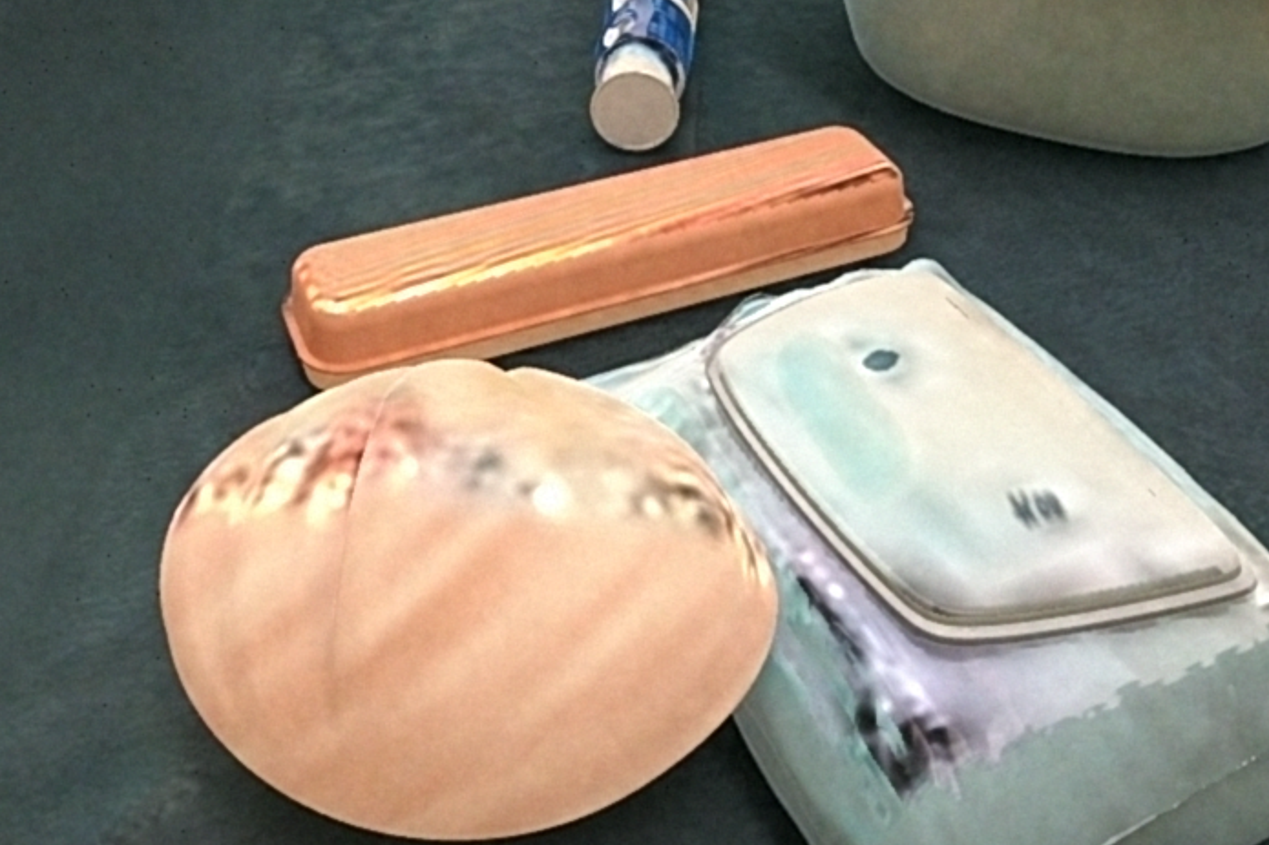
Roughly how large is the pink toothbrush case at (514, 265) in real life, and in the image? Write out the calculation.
Real size ≈ 19.6 cm
Endpoints: (285, 322), (897, 170)
Size in pixels = √((897 - 285)² + (322 - 170)²) = 631 px
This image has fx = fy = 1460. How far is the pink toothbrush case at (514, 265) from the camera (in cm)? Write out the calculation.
Depth = focal length · real size / size in pixels = 1460 · 19.6 / 631 = 45.4 cm
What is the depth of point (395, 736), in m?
0.259
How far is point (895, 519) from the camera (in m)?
0.299
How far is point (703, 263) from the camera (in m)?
0.449
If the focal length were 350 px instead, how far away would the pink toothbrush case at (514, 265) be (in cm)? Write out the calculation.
Depth = focal length · real size / size in pixels = 350 · 19.6 / 631 = 10.9 cm
